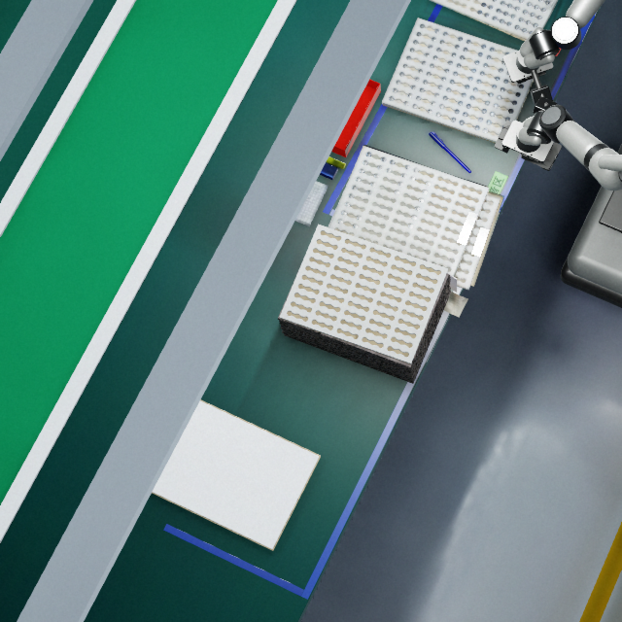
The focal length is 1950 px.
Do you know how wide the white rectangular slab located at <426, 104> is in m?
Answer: 0.31
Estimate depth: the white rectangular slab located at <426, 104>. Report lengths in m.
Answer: 4.59
